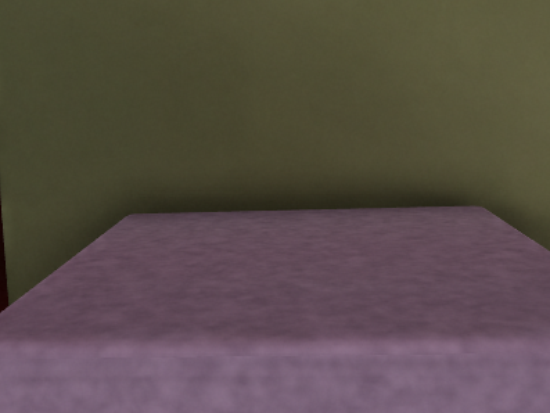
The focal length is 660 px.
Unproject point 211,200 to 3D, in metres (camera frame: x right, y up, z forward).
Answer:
(-0.011, 0.001, 0.109)

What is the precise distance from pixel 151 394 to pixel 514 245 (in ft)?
0.157

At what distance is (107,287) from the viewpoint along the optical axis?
0.068 meters

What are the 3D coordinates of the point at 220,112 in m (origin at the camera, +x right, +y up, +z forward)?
(-0.009, 0.015, 0.106)

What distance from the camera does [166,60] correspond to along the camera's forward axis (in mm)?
105

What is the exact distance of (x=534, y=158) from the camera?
4.16 inches

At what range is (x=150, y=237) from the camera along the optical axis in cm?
9.0

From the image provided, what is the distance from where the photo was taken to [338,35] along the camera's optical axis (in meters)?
0.103

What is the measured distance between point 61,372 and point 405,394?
0.086ft

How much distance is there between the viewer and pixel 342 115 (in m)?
0.106

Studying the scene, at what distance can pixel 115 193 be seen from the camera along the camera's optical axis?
0.358 ft

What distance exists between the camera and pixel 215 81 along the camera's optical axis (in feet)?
0.345

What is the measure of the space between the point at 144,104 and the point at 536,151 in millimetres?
63

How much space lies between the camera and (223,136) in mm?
107

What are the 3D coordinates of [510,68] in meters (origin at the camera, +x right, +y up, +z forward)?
(0.037, 0.022, 0.103)
